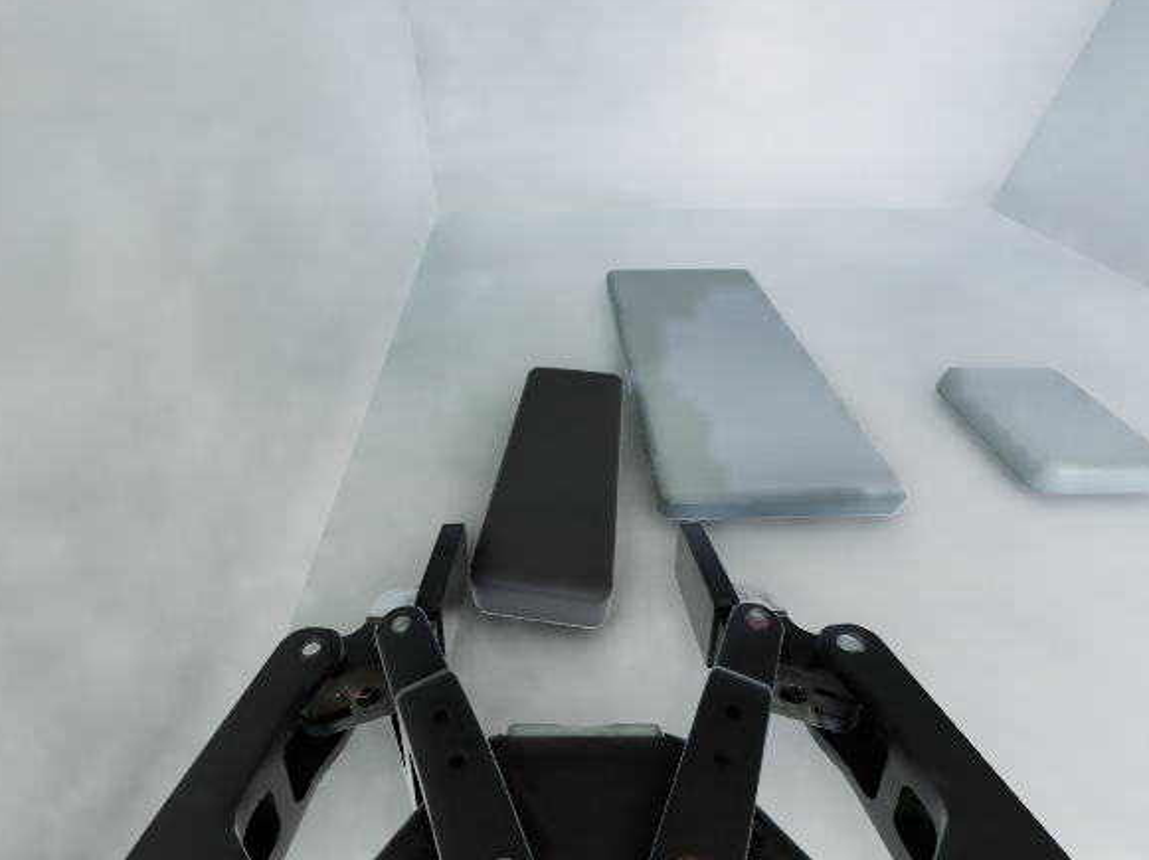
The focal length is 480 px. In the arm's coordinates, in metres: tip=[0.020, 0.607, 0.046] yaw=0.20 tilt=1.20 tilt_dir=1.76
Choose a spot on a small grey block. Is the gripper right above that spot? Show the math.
Small grey block: pixel (1092, 457)
Where the gripper would land: (569, 558)
Offset right in the picture: about 0.214 m
Offset up in the picture: about 0.036 m
Picture right, in the arm's axes = (cos(yaw), sin(yaw)) = (cos(0.20), sin(0.20)) = (0.980, 0.199)
Picture up, in the arm's axes = (-sin(yaw), cos(yaw)) = (-0.199, 0.980)
Move = offset right * picture right + offset up * picture up = 0.214 * (0.980, 0.199) + 0.036 * (-0.199, 0.980) = (0.203, 0.078) m
Target = tip + move = (0.020, 0.607) + (0.203, 0.078) = (0.223, 0.685) m
Distance to move = sqrt(0.203^2 + 0.078^2) = 0.217 m
Lined up (within 0.02 m)? 0.217 >= 0.02, so no
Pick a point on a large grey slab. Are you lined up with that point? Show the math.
Large grey slab: pixel (726, 364)
Where the gripper would land: (569, 558)
Offset right in the picture: about 0.082 m
Offset up in the picture: about 0.099 m
Picture right, in the arm's axes = (cos(yaw), sin(yaw)) = (cos(0.20), sin(0.20)) = (0.980, 0.199)
Picture up, in the arm's axes = (-sin(yaw), cos(yaw)) = (-0.199, 0.980)
Move = offset right * picture right + offset up * picture up = 0.082 * (0.980, 0.199) + 0.099 * (-0.199, 0.980) = (0.061, 0.113) m
Target = tip + move = (0.020, 0.607) + (0.061, 0.113) = (0.081, 0.720) m
Distance to move = sqrt(0.061^2 + 0.113^2) = 0.128 m
Lined up (within 0.02 m)? 0.128 >= 0.02, so no
